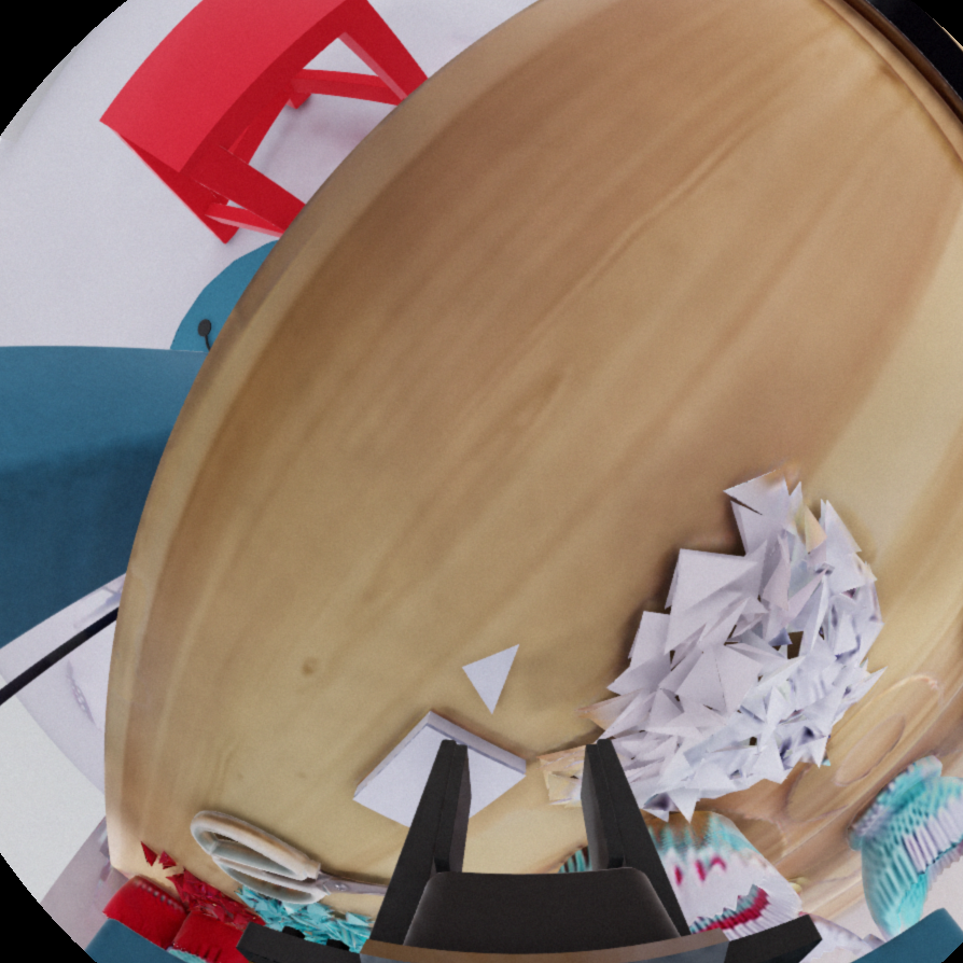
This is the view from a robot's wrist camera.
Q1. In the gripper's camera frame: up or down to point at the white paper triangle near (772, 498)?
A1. Looks like up.

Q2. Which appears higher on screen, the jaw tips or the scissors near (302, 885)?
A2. In the photo, the jaw tips appear higher than the scissors near (302, 885).

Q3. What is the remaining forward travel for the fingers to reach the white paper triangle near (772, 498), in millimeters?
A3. The white paper triangle near (772, 498) is 19 mm ahead.

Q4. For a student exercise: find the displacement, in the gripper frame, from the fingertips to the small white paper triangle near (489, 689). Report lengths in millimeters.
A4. About 12 mm left, 12 mm up and 27 mm forward.

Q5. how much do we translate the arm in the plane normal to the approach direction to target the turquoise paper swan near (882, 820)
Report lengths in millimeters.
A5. Go 231 mm right and 135 mm down.

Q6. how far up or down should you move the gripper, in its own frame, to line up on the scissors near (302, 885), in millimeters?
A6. The gripper's vertical error to the scissors near (302, 885), expressed in its own frame, is 157 mm down.

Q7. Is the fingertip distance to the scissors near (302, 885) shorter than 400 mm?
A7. Yes

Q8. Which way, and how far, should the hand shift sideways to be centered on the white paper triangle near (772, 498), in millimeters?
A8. 74 mm right, more or less.

